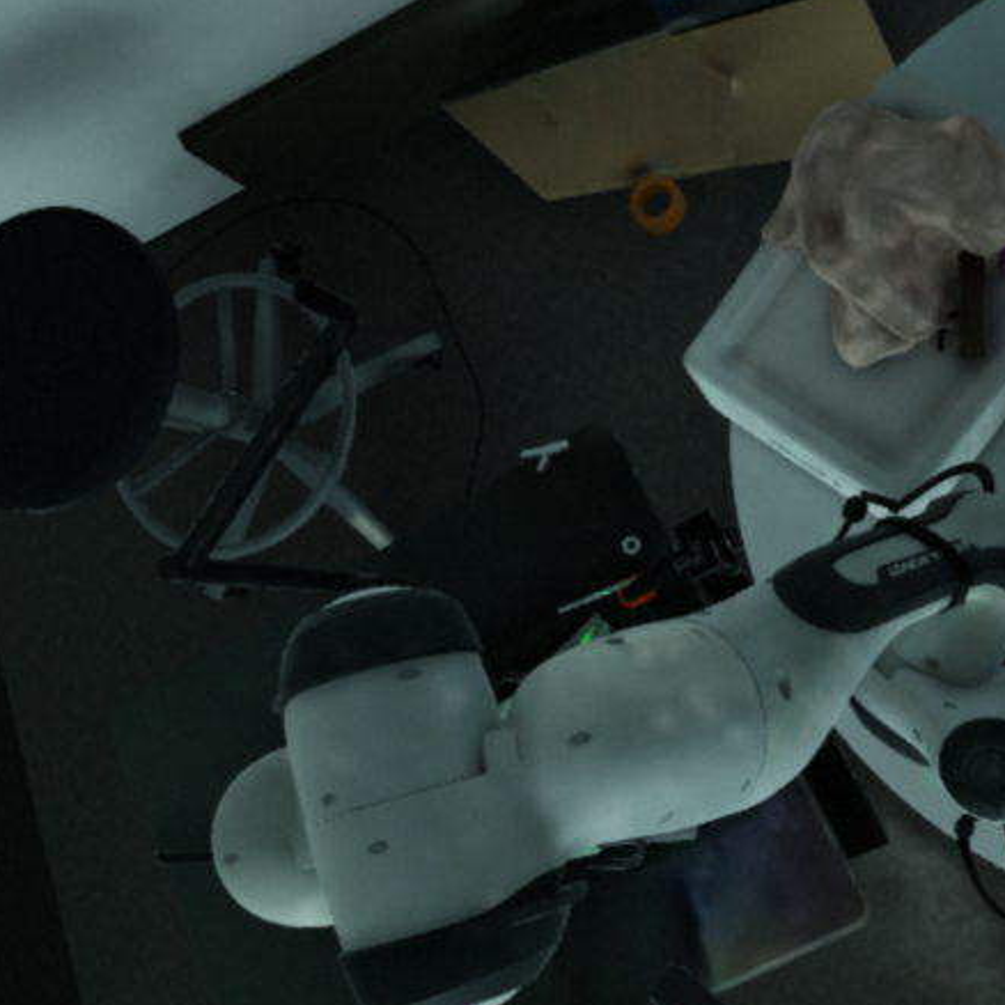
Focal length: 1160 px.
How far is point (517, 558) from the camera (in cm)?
133.1
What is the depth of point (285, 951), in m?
1.378
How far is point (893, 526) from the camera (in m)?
0.719
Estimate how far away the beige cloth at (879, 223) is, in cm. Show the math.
Real size ≈ 18.4 cm
Edge pixels: (812, 269), (999, 142)
Size in pixels = √((999 − 812)² + (269 − 142)²) = 226 px
Depth = focal length × real size ÷ size in pixels = 1160 × 18.4 ÷ 226 = 94.4 cm
